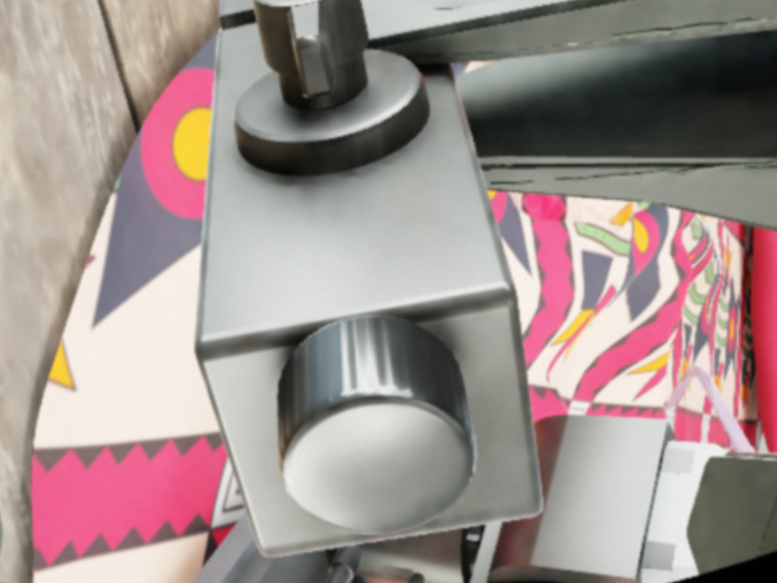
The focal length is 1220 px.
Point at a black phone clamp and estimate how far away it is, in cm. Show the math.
Position in the image: (316, 256)
Endpoints: (199, 279), (500, 233)
Span in pixels = sqrt((500 - 199)^2 + (279 - 233)^2) = 304 px
Physical span: about 3.0 cm
Distance = focal length * physical span / span in pixels = 1220 * 3.0 / 304 = 12.0 cm
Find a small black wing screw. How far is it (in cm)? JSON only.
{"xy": [319, 71], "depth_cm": 12.3}
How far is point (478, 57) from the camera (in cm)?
14.6
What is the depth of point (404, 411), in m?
0.102
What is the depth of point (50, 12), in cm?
41.9
